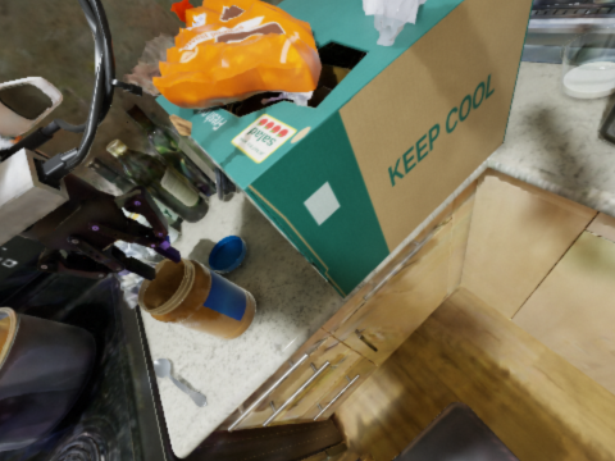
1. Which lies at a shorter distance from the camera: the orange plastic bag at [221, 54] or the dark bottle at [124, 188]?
The orange plastic bag is nearer the lens.
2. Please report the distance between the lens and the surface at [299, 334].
44.6 cm from the camera.
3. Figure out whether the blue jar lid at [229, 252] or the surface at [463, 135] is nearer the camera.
The surface at [463, 135] is nearer the lens.
